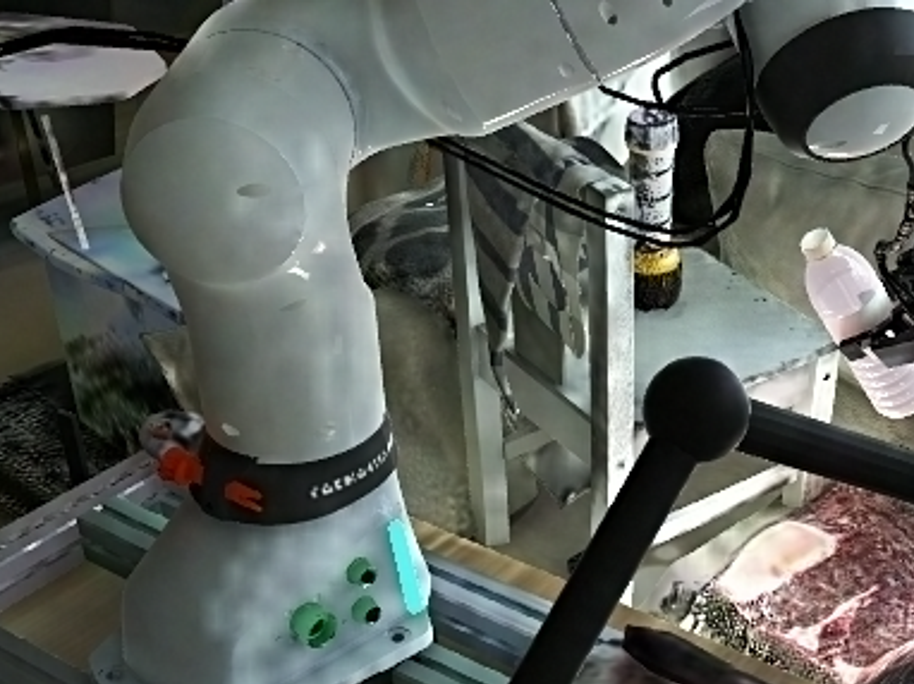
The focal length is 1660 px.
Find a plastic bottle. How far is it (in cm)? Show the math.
Pixel: (845, 309)
Edge pixels: (815, 310), (875, 274)
Apparent span = sqrt((875 - 815)**2 + (310 - 274)**2) = 70 px
Real span ~ 6.1 cm
Depth = focal length * real span / apparent span = 1660 * 6.1 / 70 = 144.7 cm
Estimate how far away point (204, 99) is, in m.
0.832
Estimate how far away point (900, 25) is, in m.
0.882
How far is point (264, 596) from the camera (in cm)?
99.0
